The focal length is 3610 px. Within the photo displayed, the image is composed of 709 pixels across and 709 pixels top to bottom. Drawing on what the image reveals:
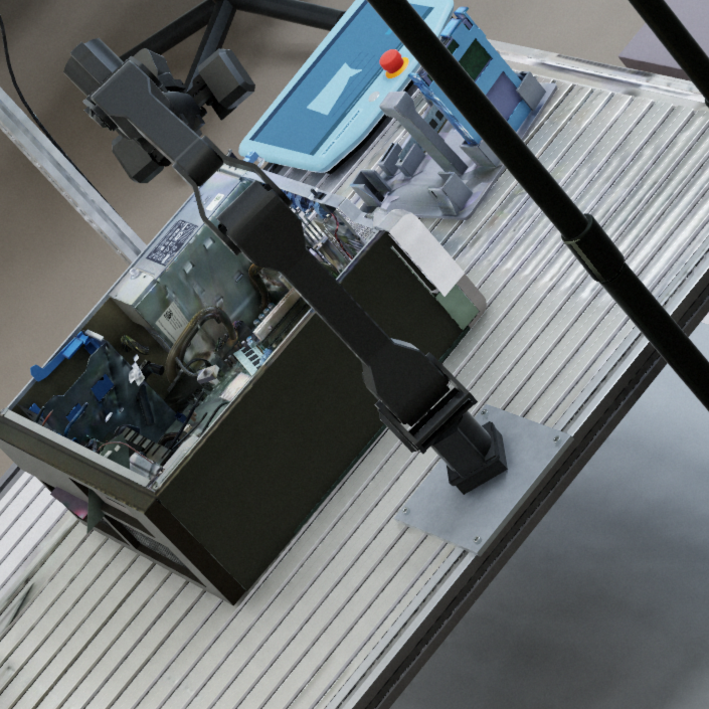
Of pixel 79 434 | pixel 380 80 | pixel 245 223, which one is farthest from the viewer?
pixel 380 80

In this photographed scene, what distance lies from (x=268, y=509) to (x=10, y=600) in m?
0.462

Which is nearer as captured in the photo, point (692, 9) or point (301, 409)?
point (301, 409)

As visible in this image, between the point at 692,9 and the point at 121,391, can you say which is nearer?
the point at 121,391

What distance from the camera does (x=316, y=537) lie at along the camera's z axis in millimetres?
4116

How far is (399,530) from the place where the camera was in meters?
4.026

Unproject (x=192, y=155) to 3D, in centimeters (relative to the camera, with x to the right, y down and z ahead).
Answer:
(-17.3, -21.3, 386.1)

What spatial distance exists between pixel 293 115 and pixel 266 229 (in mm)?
904

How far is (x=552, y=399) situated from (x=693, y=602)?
55.5 cm

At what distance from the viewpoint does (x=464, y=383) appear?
13.592 ft

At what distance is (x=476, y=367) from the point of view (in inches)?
163.37

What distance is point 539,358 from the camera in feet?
13.405

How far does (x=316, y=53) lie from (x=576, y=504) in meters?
0.692

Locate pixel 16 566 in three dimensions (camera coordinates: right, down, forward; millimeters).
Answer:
(-417, 262, 4462)

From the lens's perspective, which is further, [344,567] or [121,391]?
[121,391]

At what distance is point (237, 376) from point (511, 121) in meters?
0.459

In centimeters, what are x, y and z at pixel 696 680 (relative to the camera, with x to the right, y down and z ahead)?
(41.3, 39.4, 436.7)

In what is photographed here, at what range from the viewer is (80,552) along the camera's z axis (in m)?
4.392

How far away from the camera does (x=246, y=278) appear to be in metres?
4.439

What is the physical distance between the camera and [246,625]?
4.083 metres

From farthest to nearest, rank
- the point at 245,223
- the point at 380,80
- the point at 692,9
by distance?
1. the point at 692,9
2. the point at 380,80
3. the point at 245,223

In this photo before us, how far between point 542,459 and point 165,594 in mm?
537

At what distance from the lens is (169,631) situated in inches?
164.17
